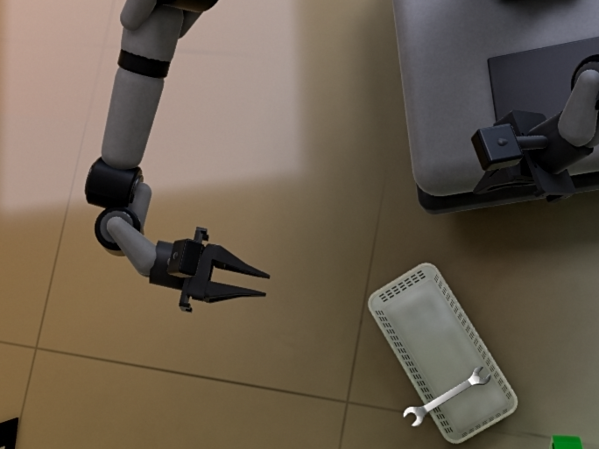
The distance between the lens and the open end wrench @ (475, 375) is 173 centimeters.
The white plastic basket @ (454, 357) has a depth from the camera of 177 centimeters.
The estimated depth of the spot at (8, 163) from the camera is 209 centimeters.
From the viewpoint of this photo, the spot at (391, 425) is 177 centimeters away.
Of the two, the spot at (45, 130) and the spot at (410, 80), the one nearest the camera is the spot at (410, 80).
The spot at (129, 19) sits 128 centimeters from the camera.
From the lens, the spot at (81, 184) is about 204 centimeters away.
